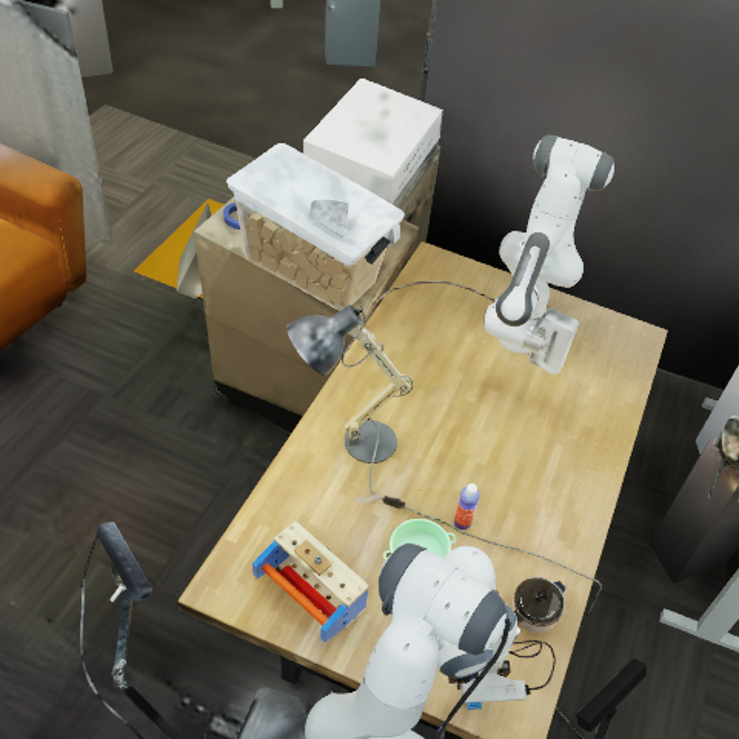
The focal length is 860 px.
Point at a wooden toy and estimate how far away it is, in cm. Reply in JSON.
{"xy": [336, 578], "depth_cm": 201.3}
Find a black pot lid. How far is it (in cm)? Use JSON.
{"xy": [542, 593], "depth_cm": 208.9}
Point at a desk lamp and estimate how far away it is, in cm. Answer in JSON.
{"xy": [313, 334], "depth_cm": 205.0}
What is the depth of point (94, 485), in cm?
309.2
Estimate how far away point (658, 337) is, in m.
2.898
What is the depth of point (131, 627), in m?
2.766
